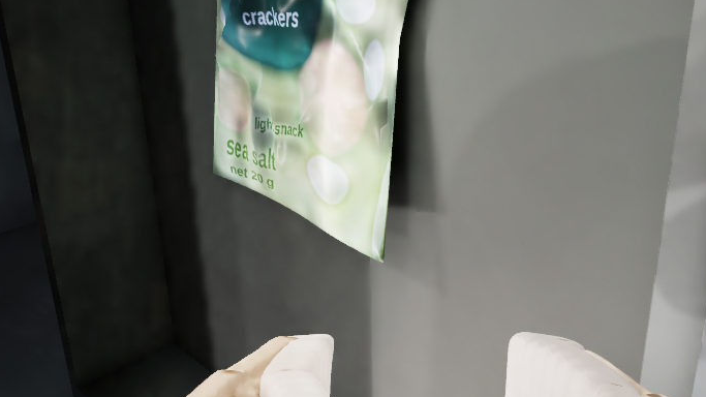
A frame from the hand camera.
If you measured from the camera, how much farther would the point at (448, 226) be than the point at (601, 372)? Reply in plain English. Relative to the point at (601, 372), the point at (448, 226) is further back by 8.8 inches.
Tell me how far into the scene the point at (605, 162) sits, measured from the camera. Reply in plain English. From the viewpoint of this photo, the point at (605, 162) is 11.2 inches away.
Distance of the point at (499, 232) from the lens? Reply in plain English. Seen from the camera, the point at (499, 232) lies at a depth of 13.2 inches.
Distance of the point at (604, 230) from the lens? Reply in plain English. Seen from the camera, the point at (604, 230) lies at a depth of 11.5 inches.
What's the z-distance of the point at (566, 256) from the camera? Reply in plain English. From the look of it, the point at (566, 256) is 12.2 inches from the camera.
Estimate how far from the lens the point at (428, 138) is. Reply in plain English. Looking through the camera, the point at (428, 138) is about 13.8 inches away.
